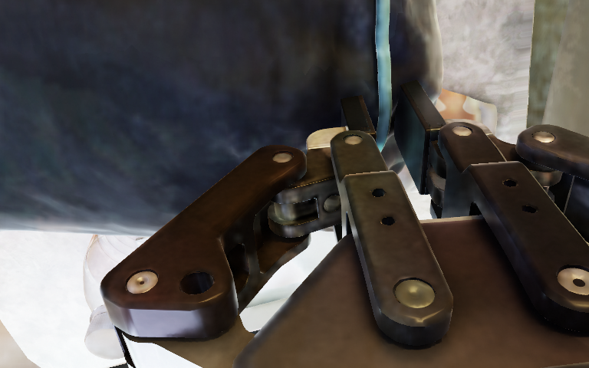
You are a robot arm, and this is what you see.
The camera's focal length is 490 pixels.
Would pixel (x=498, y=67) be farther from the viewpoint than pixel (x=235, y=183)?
yes
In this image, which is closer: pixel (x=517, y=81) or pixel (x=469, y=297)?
pixel (x=469, y=297)
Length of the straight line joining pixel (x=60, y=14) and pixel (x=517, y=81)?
~38.3 cm
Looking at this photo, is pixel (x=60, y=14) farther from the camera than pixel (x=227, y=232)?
yes
